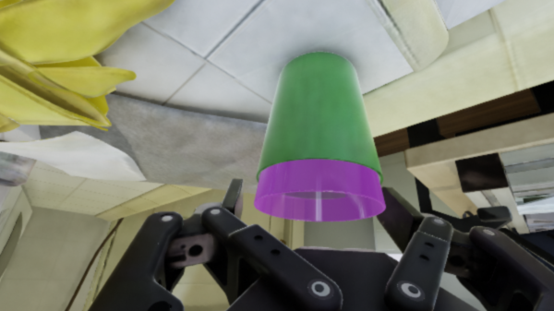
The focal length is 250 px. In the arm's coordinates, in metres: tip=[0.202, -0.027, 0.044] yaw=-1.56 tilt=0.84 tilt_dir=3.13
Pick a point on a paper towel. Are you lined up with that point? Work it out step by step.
Paper towel: at (78, 159)
Going straight down, the gripper lands at: (310, 109)
Offset right in the picture ≈ -0.233 m
Offset up in the picture ≈ -0.104 m
Picture right, in the arm's axes = (cos(yaw), sin(yaw)) = (cos(-1.56), sin(-1.56)) = (0.011, -1.000)
Picture up, in the arm's axes = (-sin(yaw), cos(yaw)) = (1.000, 0.011)
Move = offset right × picture right + offset up × picture up = -0.233 × (0.011, -1.000) + (-0.104) × (1.000, 0.011) = (-0.107, 0.232) m
Goal = tip + move = (0.202, -0.027) + (-0.107, 0.232) = (0.095, 0.205) m
Length of the move = √((-0.107)² + 0.232²) = 0.255 m
Lined up (within 0.02 m)? 0.255 ≥ 0.02, so no
